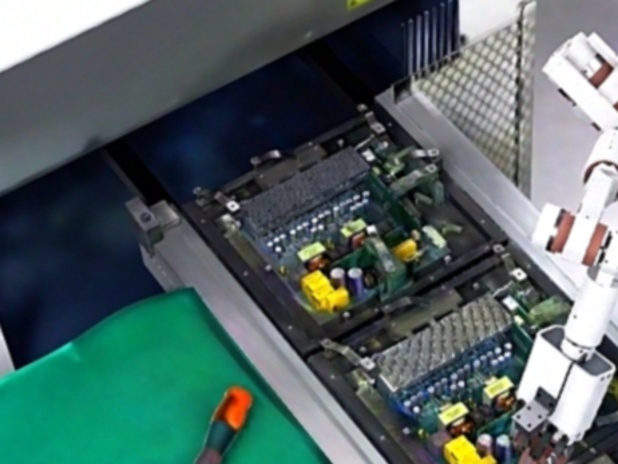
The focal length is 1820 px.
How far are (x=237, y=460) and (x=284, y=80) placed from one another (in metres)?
0.793

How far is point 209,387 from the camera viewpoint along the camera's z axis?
217.6 cm

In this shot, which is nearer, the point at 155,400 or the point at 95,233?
the point at 155,400

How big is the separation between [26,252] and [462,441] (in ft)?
2.501

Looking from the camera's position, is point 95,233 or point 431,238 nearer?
point 431,238

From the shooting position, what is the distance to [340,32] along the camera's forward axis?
9.133ft

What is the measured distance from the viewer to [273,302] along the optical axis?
2.251 metres

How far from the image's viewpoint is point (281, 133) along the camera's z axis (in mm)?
2657

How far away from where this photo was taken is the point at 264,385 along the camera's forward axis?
7.122 feet

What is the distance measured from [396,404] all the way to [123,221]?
59.3 cm

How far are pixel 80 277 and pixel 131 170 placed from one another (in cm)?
17.6

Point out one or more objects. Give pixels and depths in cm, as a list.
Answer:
- orange handled screwdriver (228,416): 210.2 cm

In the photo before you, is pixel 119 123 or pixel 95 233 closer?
pixel 119 123

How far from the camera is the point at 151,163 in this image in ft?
8.651

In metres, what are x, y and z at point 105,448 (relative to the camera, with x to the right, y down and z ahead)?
(-0.239, 0.254, 2.130)

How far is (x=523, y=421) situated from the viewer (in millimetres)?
1914

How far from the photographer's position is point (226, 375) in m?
2.185

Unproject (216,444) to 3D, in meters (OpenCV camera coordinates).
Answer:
(-0.107, 0.244, 2.083)
